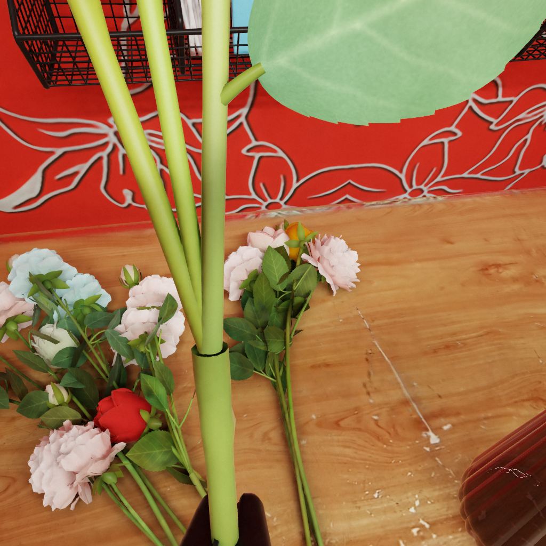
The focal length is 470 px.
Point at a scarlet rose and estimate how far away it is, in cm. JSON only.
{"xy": [128, 409], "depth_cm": 43.8}
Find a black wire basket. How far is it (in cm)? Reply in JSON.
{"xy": [15, 11], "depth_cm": 33.9}
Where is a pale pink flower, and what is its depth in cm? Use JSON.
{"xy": [81, 448], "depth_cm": 38.8}
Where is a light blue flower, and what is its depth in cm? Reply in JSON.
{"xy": [70, 291], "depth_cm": 52.1}
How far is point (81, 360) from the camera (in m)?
0.51
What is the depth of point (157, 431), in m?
0.44
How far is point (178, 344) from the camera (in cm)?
54.3
